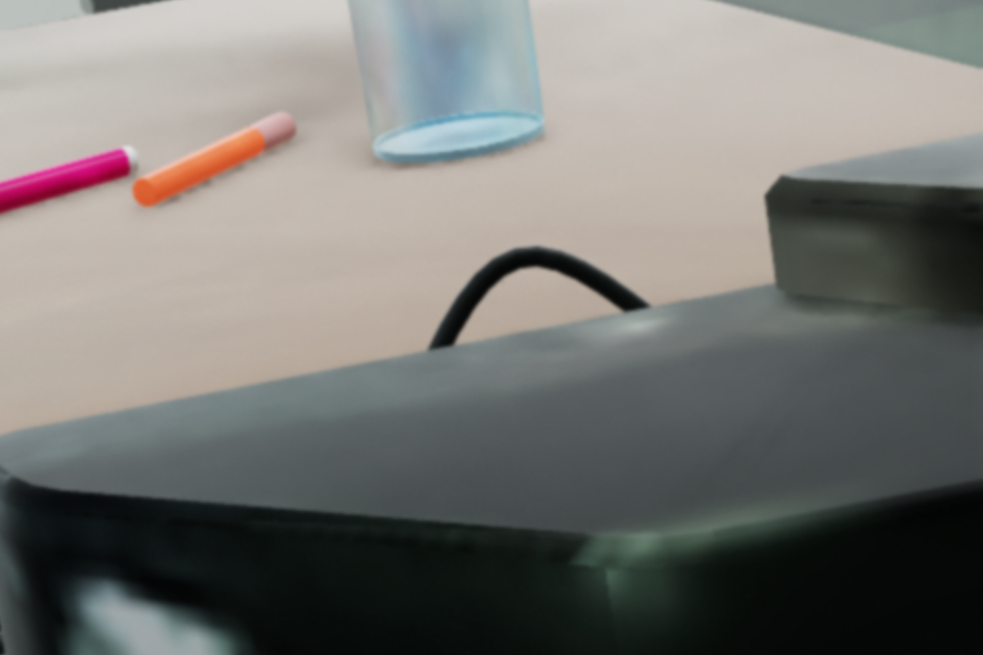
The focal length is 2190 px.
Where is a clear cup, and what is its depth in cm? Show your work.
Pixel: (471, 73)
Edges: (356, 54), (532, 29)
Apparent size = sqrt((532 - 356)^2 + (54 - 29)^2) = 178 px
Physical size ≈ 8.2 cm
Depth = focal length * physical size / apparent size = 2190 * 8.2 / 178 = 100.9 cm
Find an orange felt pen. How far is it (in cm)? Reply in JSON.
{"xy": [229, 149], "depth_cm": 105.7}
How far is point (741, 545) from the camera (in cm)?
33.9
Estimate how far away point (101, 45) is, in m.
1.547
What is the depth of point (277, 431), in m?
0.422
